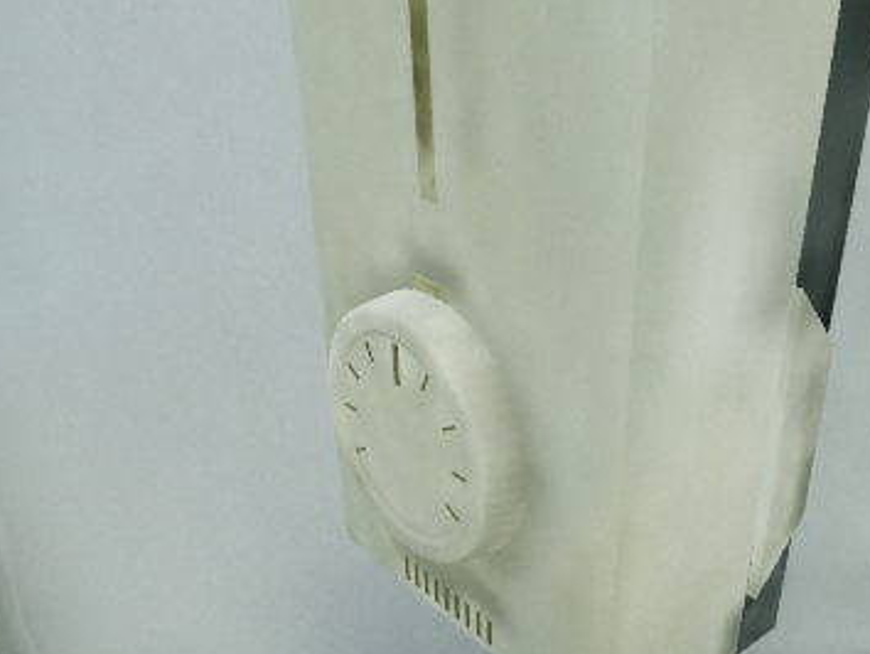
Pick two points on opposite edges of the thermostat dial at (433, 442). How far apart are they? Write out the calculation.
Physical span ≈ 3.7 cm
Opposite edges: (376, 297), (479, 555)
Span in the image = √((479 - 376)² + (555 - 297)²) = 278 px
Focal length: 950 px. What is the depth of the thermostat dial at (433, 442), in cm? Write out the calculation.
Distance = focal length · physical span / span in the image = 950 · 3.7 / 278 = 12.6 cm
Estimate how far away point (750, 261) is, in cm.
11.1
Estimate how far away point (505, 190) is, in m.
0.110
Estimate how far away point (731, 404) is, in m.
0.121
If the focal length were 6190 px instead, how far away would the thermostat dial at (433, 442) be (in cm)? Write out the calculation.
Distance = focal length · physical span / span in the image = 6190 · 3.7 / 278 = 82.4 cm
